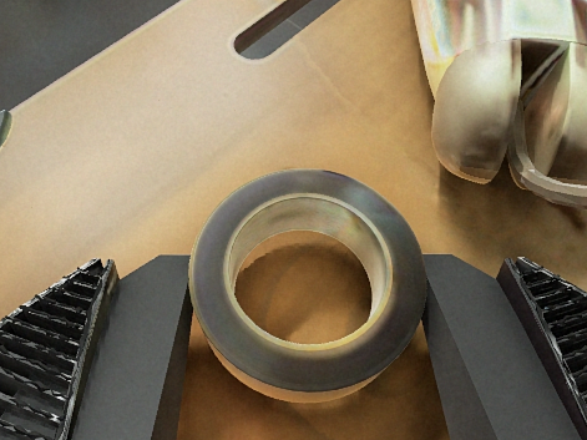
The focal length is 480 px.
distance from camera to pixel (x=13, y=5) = 36.0 inches
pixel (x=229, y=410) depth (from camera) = 4.9 inches
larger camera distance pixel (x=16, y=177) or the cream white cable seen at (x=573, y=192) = pixel (x=16, y=177)
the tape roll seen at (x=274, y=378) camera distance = 4.0 inches
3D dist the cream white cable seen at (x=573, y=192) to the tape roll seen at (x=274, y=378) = 3.2 inches
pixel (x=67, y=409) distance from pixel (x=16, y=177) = 4.1 inches
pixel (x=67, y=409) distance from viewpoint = 3.0 inches
